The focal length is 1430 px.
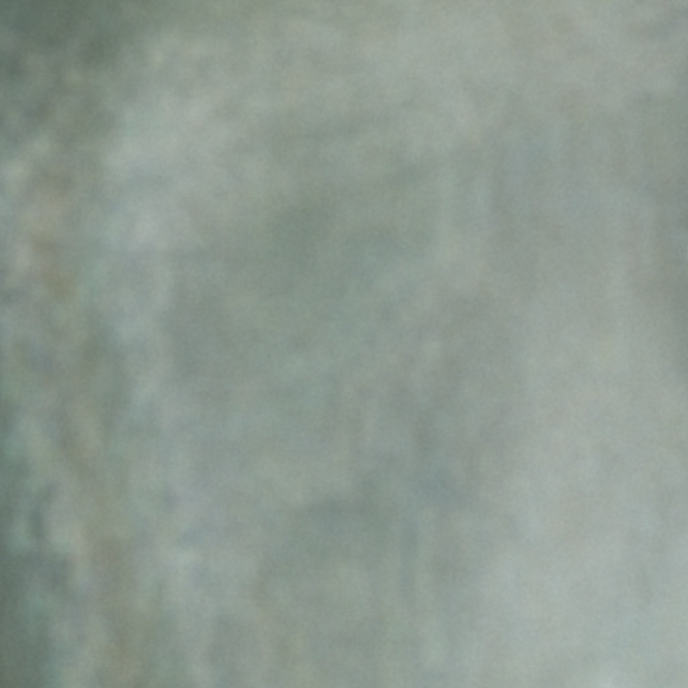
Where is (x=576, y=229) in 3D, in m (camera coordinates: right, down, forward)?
(0.043, -0.021, 0.261)

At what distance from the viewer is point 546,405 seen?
0.843 ft

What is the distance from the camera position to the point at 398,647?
0.250 metres

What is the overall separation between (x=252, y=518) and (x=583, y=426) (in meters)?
0.062

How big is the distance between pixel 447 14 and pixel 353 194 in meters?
0.037

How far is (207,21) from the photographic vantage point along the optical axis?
0.862ft

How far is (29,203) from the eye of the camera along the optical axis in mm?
259

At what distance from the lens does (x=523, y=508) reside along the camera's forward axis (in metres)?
0.254

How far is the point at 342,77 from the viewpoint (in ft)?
0.874

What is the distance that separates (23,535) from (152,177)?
7.0cm

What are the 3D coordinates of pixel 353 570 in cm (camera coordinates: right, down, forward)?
(0.2, 4.1, 25.4)

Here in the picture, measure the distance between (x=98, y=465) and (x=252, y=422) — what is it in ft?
0.093

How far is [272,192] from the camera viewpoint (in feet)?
0.881

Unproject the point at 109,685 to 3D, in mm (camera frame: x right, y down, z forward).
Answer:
(-40, 58, 243)

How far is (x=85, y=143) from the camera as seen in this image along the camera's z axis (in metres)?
0.263

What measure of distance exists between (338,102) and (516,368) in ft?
0.194

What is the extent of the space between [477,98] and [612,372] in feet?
0.184

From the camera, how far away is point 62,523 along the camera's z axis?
0.813 feet
